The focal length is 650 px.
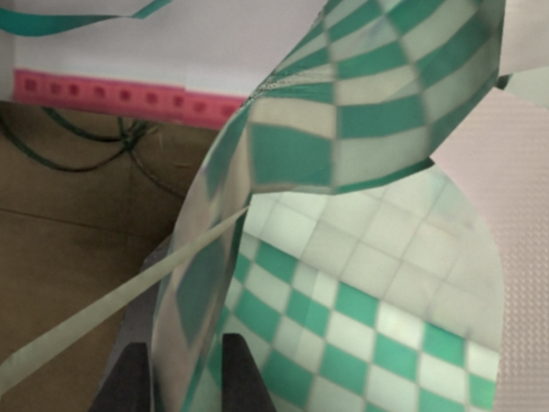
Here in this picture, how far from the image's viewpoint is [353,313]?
196 millimetres

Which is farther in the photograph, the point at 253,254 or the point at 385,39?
the point at 253,254

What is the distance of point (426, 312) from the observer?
0.205 m

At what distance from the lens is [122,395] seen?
0.090m

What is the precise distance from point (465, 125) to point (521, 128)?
1.0 centimetres

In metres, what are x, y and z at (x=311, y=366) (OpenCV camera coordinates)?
(0.010, 0.042, 0.171)

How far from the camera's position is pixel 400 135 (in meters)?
0.094

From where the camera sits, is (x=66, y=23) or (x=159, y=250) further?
(x=159, y=250)

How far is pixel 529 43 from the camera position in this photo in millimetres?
73

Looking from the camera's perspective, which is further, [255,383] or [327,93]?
[327,93]

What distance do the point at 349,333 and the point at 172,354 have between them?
0.102 meters

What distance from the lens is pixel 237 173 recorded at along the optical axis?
88 mm

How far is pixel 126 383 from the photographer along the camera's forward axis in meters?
0.092

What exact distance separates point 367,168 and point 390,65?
0.130 feet

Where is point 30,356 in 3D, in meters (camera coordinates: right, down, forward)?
(-0.023, 0.015, 0.060)

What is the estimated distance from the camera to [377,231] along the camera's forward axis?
20.2 cm

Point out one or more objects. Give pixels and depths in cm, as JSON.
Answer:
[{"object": "dark green strands", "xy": [131, 140], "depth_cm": 103.0}]

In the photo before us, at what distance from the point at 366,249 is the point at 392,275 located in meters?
0.011
